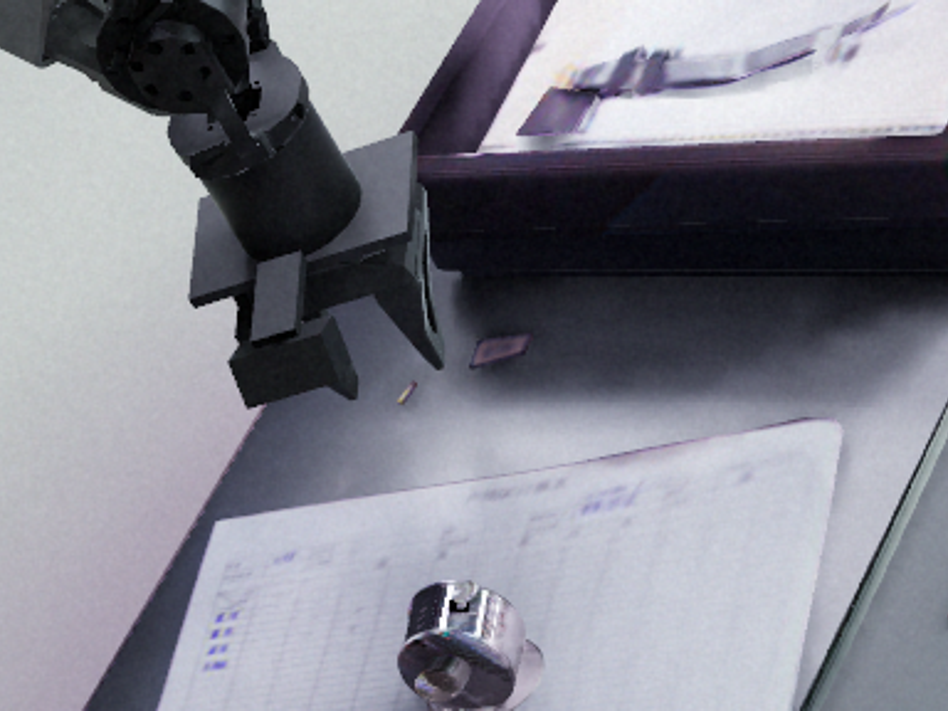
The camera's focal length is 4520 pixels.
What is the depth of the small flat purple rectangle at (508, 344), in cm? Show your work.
Actual size ≈ 2.9 cm
Opposite edges: (471, 356), (532, 338)
Size in pixels = √((532 - 471)² + (356 - 338)²) = 64 px
Distance from the camera = focal length × actual size / size in pixels = 4520 × 2.9 / 64 = 204.8 cm
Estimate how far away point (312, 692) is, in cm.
189.5
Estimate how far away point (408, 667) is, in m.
1.831
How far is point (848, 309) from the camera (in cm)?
194.8
